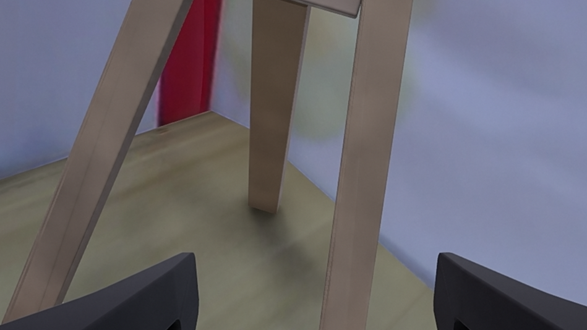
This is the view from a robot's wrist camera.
Input: Which direction and how far sideways to align the fingertips with the spot at (396, 98)? Report lengths in inches.
Output: right 1.2 inches
Input: If I want the jaws centered on the spot at (396, 98) vertically in the wrist view, how far up or down do I go? Report lengths in inches.
Output: up 0.6 inches
Input: relative position of the spot at (354, 311) wrt fingertips in gripper coords
Report lengths in inches.
Output: right 0.6 inches, down 2.6 inches, forward 3.0 inches
Input: Looking down the gripper's axis, how far ahead of the tips is the spot at (396, 98)? Report lengths in inches.
Output: approx. 3.6 inches
